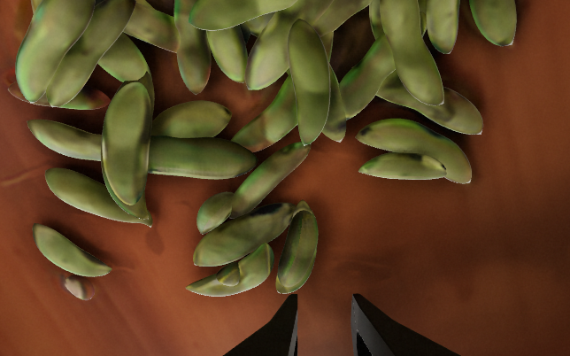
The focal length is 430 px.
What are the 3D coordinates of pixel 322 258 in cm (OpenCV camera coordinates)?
(1.4, 3.0, 16.1)

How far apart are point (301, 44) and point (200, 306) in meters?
0.11

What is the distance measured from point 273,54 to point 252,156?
34 millimetres

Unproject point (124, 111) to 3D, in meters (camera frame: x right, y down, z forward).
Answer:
(-0.048, -0.020, 0.130)

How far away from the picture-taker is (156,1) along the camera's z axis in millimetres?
131

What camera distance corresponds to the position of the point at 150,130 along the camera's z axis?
0.14m

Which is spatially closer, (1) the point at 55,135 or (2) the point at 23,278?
(1) the point at 55,135

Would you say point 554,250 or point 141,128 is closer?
point 141,128

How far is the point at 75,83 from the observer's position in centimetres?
12.3

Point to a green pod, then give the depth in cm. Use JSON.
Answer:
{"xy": [136, 98], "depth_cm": 13.1}

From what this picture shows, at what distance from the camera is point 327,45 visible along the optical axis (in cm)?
12.8

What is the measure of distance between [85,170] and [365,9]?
10.7 centimetres

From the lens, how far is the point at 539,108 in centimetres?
14.0

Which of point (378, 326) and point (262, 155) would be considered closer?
point (378, 326)

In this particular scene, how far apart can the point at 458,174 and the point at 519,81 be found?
0.04 meters

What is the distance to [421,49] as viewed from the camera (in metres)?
0.12

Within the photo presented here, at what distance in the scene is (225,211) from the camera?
147 mm

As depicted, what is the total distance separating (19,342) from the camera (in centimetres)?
17.6
